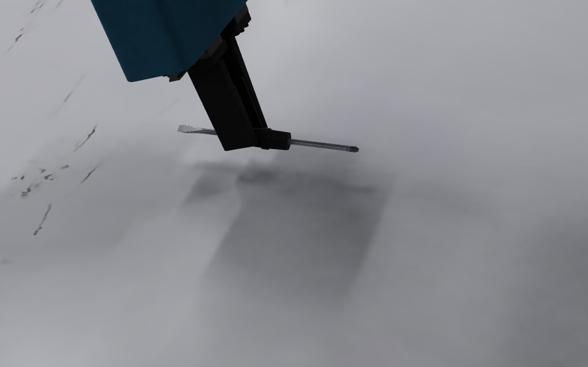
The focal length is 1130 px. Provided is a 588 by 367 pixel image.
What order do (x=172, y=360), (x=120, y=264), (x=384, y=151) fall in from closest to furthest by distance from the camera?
(x=172, y=360) < (x=120, y=264) < (x=384, y=151)

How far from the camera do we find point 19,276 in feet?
2.194

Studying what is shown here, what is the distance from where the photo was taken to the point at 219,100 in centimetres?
72.6

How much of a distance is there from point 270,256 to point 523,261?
14.9cm

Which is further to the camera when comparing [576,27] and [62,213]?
[576,27]

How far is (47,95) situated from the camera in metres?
0.862

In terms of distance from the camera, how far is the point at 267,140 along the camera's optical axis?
2.439 feet

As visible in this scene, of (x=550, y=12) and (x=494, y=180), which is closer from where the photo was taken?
(x=494, y=180)

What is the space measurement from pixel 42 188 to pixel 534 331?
339 millimetres

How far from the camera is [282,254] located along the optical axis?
2.216ft

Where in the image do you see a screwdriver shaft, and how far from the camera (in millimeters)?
[278,140], 741 millimeters

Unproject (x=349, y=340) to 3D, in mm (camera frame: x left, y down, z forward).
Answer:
(-30, 85, 607)

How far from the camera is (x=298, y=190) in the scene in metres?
0.734

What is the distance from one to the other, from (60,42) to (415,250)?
410mm

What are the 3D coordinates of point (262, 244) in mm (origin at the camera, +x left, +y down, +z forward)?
(19, 37, 685)

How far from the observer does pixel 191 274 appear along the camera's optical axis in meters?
0.662

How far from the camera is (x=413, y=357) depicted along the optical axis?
0.593 meters

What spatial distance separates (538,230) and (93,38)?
436 millimetres
